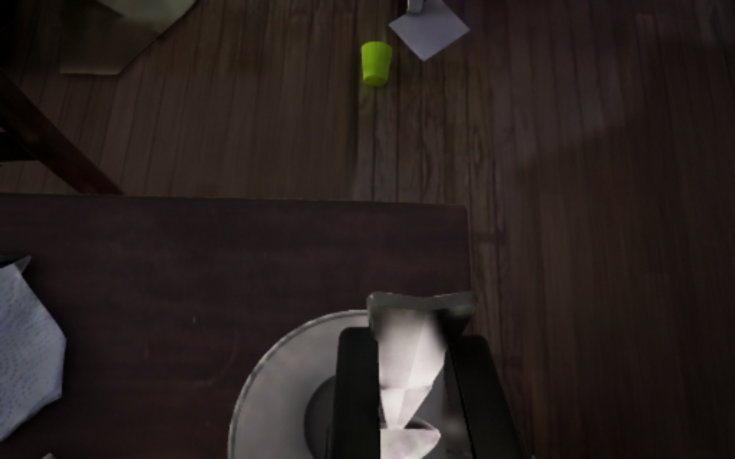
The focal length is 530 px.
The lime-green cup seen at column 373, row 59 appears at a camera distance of 126.7 cm.
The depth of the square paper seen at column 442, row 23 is 138.0 cm.
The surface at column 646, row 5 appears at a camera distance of 142.5 cm.
